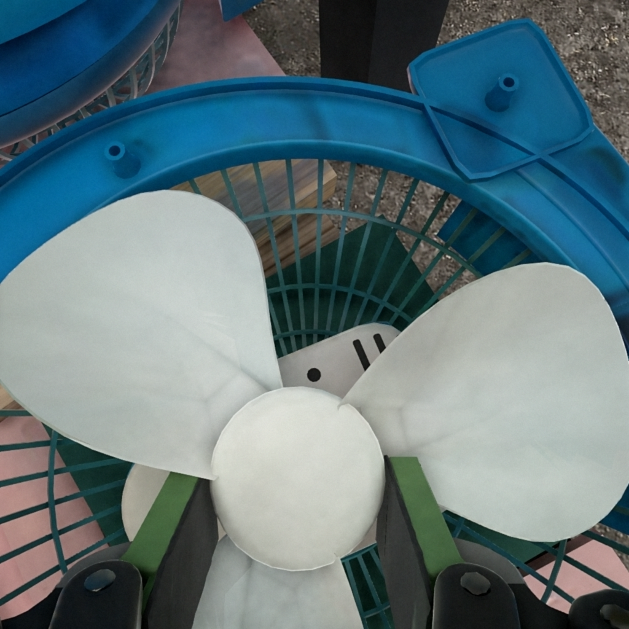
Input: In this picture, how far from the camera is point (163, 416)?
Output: 119 millimetres
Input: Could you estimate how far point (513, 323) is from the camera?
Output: 122 millimetres
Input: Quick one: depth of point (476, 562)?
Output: 82 millimetres
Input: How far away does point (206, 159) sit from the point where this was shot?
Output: 165 millimetres
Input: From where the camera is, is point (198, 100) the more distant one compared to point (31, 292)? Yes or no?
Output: yes
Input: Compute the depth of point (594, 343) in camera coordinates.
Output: 124 millimetres
